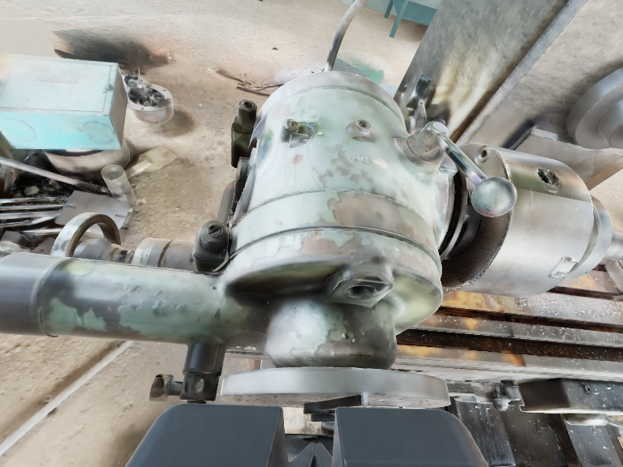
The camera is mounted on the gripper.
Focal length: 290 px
left or right from the gripper to the surface at (376, 92):
right
left or right from the gripper to the surface at (295, 443):
left
left or right from the gripper to the surface at (508, 203):
right
the surface at (295, 443) depth estimate:
7 inches
forward reach from the jaw tips to the surface at (508, 203):
2 inches
end effector to the surface at (376, 92) axial:
7 inches
